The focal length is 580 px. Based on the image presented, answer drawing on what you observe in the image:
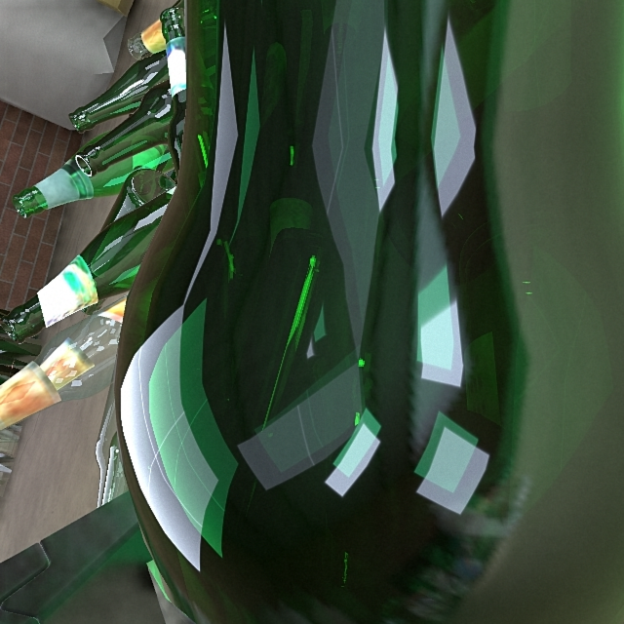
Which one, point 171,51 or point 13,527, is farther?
point 13,527

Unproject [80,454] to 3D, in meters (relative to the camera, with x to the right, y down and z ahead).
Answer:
(-0.429, 0.264, 1.076)

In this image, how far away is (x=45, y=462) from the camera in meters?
1.38

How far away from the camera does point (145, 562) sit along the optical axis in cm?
7.7

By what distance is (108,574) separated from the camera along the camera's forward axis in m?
0.07

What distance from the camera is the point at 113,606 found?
0.07 meters

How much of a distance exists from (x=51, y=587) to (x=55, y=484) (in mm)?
1300

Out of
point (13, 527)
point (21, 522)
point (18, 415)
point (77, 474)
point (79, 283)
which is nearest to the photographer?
point (18, 415)

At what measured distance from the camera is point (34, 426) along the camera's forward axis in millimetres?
1716

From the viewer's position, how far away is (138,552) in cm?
7.5

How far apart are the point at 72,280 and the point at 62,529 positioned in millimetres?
467

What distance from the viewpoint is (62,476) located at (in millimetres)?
1162

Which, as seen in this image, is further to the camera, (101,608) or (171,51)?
(171,51)

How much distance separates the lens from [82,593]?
0.06 m

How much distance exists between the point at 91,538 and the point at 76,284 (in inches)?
18.51

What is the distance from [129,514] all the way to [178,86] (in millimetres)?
514

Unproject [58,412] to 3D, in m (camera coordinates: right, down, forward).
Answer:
(-0.621, 0.247, 1.421)

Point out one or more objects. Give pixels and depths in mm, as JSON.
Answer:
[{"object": "green bottle", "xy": [140, 136], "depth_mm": 606}]
